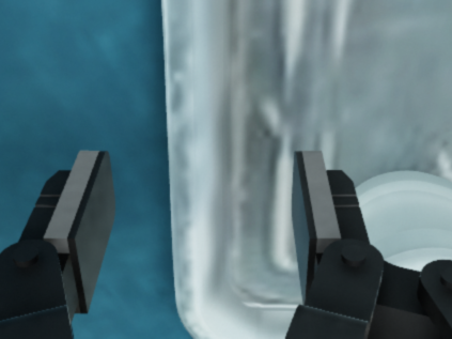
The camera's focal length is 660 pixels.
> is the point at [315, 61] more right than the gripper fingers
yep
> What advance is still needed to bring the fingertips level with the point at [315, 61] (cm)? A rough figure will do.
7 centimetres
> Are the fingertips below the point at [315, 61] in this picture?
yep
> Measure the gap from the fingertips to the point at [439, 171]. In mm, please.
113 millimetres
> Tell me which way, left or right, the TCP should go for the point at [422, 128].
right
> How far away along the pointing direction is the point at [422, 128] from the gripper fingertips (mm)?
65 millimetres
